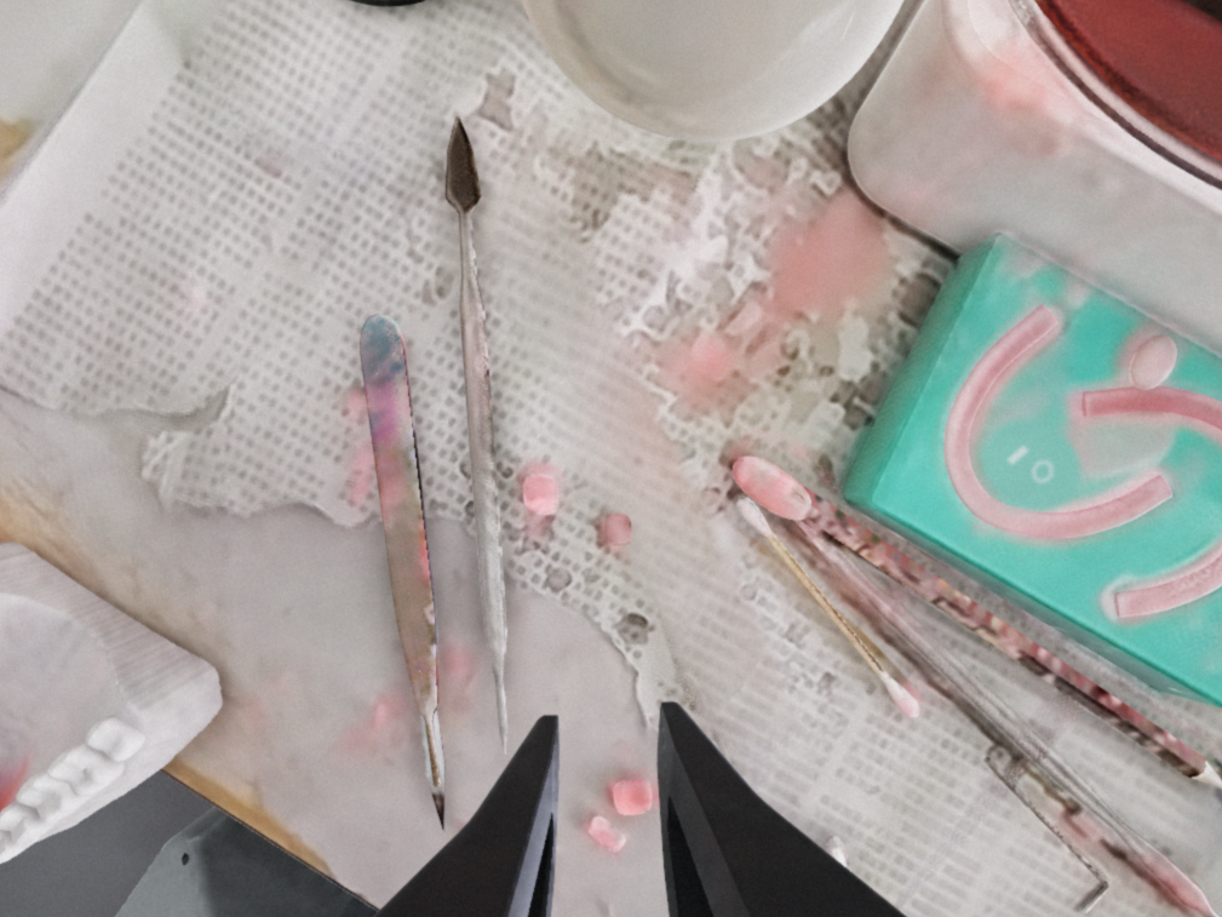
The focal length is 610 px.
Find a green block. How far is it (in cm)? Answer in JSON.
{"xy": [1015, 436], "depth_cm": 14.8}
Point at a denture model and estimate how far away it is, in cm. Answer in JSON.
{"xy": [26, 681], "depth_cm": 15.1}
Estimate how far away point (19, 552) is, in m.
0.158
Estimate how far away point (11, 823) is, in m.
0.133
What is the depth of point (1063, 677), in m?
0.159
